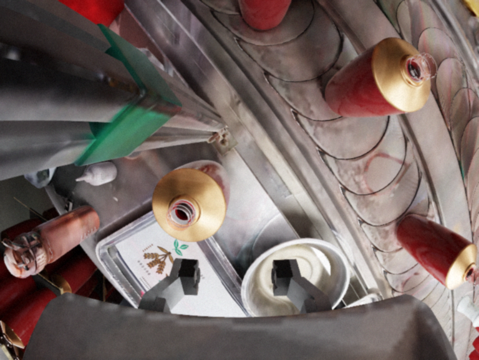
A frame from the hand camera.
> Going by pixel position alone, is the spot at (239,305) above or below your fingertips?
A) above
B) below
B
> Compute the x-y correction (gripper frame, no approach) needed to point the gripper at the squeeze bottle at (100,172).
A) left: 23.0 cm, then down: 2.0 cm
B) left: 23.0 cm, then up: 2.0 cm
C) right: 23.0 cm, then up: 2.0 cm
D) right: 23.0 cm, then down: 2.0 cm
A
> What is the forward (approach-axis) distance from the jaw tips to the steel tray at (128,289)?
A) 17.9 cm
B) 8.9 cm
A
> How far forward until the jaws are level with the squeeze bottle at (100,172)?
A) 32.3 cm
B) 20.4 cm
B
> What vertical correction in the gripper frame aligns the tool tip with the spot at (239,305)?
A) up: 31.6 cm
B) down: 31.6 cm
B
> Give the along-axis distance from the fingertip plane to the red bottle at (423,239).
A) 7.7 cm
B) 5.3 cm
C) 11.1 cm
C
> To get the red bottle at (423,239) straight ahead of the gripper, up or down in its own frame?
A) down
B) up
A
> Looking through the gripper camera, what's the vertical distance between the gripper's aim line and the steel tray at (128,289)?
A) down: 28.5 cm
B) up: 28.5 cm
A
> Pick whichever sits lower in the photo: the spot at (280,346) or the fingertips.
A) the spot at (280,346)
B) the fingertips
A
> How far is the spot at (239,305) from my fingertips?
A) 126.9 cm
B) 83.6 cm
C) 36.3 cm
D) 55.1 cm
C
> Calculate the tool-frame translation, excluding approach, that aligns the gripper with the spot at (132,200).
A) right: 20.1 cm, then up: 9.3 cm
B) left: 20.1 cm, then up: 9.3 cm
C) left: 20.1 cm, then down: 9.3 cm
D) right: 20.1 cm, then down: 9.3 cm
C
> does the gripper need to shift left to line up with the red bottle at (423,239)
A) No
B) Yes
A
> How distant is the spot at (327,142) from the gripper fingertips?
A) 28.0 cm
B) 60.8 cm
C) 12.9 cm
A
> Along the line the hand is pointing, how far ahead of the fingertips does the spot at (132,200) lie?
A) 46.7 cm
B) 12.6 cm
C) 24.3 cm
C
